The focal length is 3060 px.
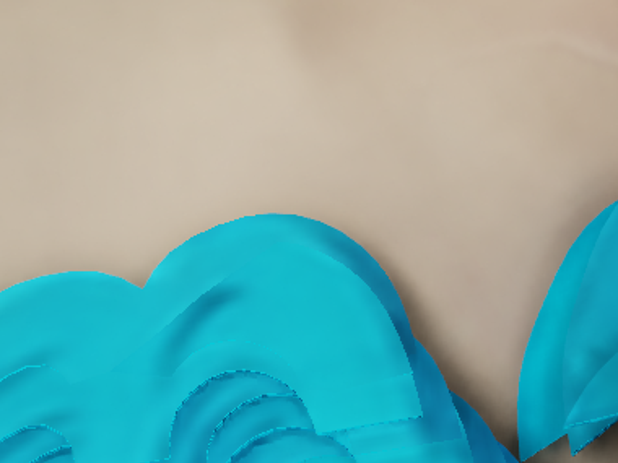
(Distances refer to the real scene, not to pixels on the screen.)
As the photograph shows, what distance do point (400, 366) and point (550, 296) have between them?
1.11 inches

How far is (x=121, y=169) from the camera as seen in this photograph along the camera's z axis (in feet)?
1.713

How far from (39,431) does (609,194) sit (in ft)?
0.333

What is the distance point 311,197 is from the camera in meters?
0.515

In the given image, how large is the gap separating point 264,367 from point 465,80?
0.063m

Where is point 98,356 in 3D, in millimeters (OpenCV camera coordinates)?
(-35, 21, 503)

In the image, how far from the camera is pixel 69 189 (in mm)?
522

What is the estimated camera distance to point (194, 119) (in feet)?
1.719

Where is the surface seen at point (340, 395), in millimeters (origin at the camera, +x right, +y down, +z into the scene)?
(5, 26, 489)

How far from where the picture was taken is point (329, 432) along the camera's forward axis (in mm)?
486

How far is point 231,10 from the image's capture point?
531 mm

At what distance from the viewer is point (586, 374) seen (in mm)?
487

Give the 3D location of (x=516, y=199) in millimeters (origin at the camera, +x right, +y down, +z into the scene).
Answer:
(34, -5, 509)

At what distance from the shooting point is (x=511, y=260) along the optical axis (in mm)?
505

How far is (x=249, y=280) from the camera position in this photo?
50.6cm

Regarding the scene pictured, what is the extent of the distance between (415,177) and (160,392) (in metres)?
0.057
